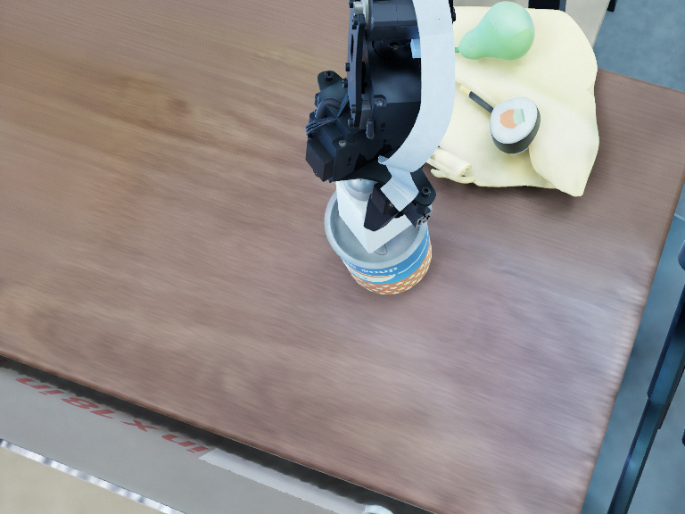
Give me the range from the camera to pixel 365,481. (in centimeters)
Somewhere near 73.7 centimeters.

Could you estimate how far pixel 610,107 is from the camera (centimeters)?
About 79.1 centimeters.

closer one? the sushi roll at 519,129 / pixel 49,9
It's the sushi roll at 519,129.

Need depth of the green pear at 501,37 from the camera. (in centimeters)
Around 76.1 centimeters.

From where this photo was taken, how far away is pixel 478,194 (centimeters)?
Roughly 78.6 centimeters.

